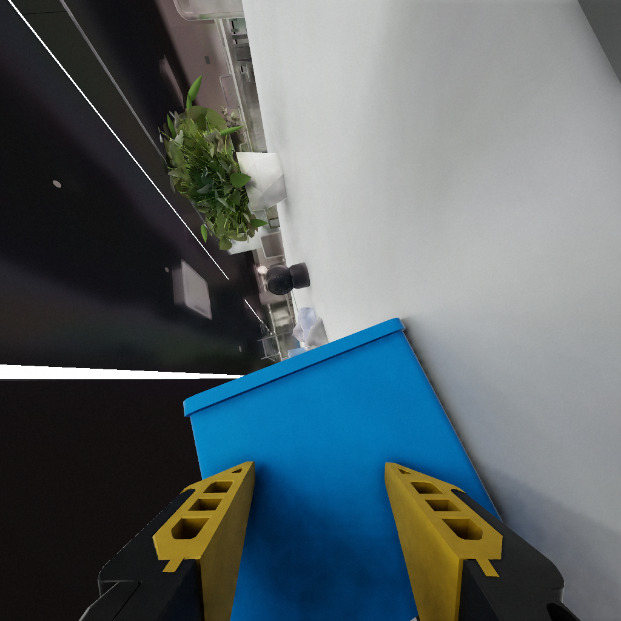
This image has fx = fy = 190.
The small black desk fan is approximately 9 cm in width.
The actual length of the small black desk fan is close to 13 cm.
